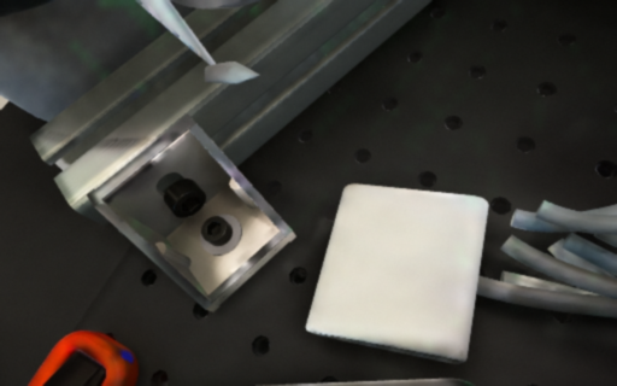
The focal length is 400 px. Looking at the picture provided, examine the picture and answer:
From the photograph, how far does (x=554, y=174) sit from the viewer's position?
5.28 inches

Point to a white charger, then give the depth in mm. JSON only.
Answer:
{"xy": [375, 256], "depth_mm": 112}

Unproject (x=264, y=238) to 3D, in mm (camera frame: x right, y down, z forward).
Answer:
(-15, 16, 140)

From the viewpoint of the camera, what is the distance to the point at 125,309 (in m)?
0.145

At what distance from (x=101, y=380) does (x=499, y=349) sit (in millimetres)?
123

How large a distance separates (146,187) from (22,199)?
0.364 feet

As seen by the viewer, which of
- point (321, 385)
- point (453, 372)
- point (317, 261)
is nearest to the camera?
point (321, 385)

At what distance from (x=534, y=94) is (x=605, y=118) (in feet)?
0.079

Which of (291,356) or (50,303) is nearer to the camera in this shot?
(291,356)

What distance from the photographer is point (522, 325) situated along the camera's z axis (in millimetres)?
118

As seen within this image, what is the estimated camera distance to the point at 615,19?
0.154 metres

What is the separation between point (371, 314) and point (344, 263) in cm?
1.6

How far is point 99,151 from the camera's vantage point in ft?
0.411

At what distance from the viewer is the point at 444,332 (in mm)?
101

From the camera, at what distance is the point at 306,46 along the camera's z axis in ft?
0.457

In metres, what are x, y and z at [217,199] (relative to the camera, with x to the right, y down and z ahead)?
(-0.034, 0.002, 0.151)

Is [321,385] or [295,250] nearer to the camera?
[321,385]

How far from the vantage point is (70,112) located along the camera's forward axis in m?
0.135
